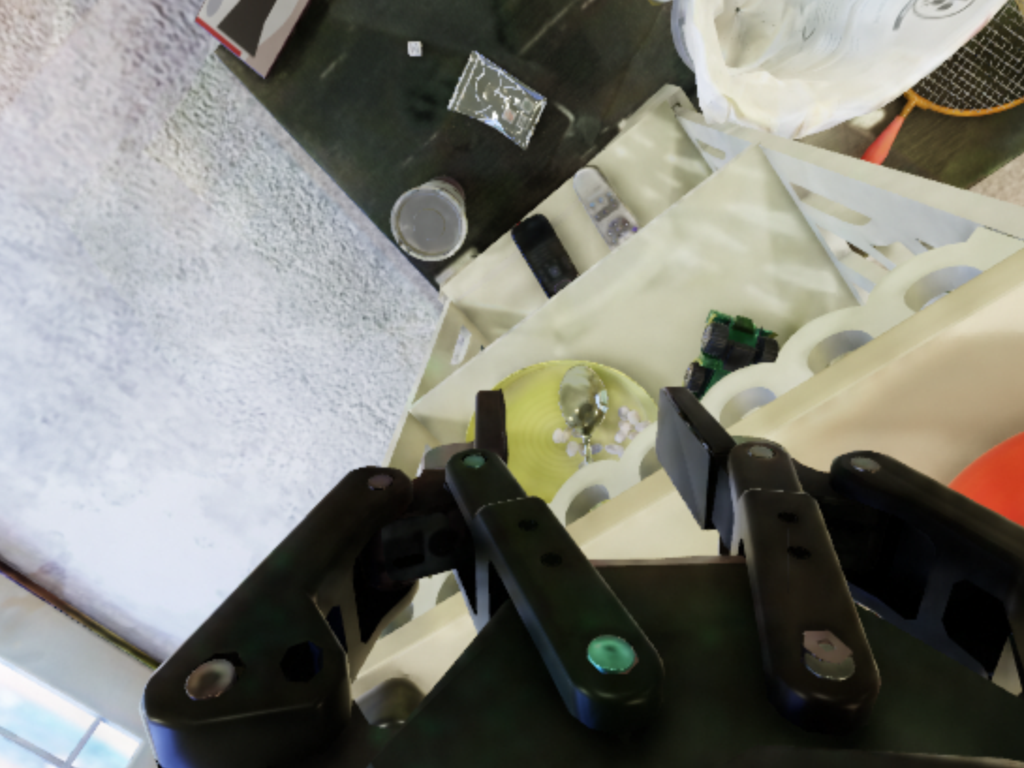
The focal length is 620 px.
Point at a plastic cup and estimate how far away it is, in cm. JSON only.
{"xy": [431, 237], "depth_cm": 75.4}
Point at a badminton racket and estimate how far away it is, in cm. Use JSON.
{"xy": [882, 145], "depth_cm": 80.5}
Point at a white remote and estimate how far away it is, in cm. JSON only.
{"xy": [619, 216], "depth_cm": 77.6}
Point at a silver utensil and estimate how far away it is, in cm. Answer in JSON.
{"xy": [589, 395], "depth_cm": 55.8}
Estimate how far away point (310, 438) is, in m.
1.542
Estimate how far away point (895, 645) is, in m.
0.083
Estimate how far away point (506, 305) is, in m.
0.862
